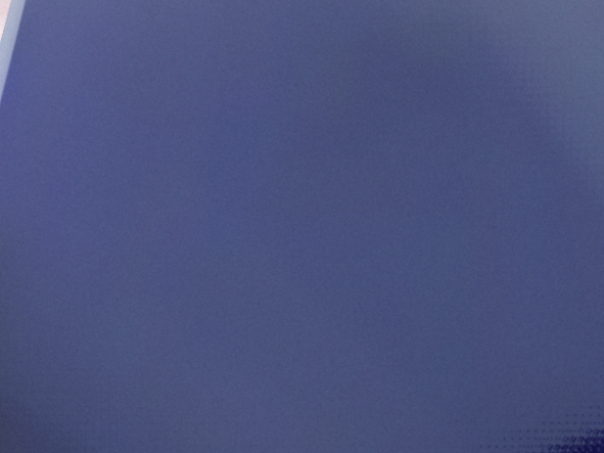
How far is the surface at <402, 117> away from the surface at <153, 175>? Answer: 2.5 cm
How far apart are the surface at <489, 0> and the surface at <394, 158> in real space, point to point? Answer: 2.4 cm
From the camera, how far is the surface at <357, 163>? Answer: 8.1 cm
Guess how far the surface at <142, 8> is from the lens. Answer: 9.5 cm
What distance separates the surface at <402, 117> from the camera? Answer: 8.4 cm
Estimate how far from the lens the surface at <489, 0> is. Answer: 9.2 cm
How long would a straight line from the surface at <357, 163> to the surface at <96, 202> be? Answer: 2.4 cm
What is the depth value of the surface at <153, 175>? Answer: 8.2 cm
